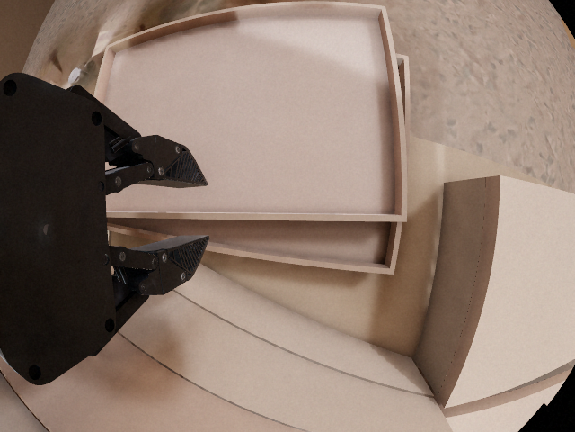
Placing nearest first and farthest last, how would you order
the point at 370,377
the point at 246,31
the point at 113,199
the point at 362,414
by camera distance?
the point at 362,414 → the point at 370,377 → the point at 246,31 → the point at 113,199

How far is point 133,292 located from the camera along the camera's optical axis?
10.5cm

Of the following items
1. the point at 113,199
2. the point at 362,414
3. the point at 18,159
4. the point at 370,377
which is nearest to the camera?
the point at 18,159

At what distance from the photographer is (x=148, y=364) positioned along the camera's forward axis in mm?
115

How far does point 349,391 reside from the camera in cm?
17.1

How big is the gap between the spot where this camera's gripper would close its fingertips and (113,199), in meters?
0.14

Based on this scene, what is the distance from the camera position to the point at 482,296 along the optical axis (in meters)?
0.16

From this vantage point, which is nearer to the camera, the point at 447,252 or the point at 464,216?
the point at 464,216

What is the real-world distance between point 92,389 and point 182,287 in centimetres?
14.1

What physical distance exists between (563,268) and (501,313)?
11.0 centimetres

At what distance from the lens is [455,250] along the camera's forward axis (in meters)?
0.22

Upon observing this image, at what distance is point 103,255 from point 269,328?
0.19m

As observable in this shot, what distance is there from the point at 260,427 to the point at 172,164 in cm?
16.5

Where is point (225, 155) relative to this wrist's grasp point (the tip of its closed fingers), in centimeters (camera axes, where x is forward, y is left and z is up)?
(3.7, -1.7, 5.5)

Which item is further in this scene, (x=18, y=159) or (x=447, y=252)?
(x=447, y=252)

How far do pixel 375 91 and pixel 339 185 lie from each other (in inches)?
4.07

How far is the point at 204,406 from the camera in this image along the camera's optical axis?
10.7cm

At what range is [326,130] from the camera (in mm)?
221

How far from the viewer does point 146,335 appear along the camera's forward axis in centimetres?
13.6

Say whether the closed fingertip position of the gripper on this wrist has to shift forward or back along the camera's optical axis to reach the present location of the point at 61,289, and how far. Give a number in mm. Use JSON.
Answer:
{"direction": "back", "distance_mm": 147}

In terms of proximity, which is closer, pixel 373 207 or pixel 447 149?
pixel 373 207

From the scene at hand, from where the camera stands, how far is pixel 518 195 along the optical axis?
0.496 feet

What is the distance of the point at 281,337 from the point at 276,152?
17.2 centimetres

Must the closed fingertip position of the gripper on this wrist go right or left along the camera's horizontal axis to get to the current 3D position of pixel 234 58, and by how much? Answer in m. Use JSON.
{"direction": "right", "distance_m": 0.020}

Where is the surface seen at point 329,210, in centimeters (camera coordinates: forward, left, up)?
(22.5, -3.8, 0.5)

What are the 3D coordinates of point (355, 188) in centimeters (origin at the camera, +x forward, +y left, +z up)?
(22.2, -6.2, 2.5)

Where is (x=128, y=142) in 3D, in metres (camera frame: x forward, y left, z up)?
(0.102, 0.078, 0.036)
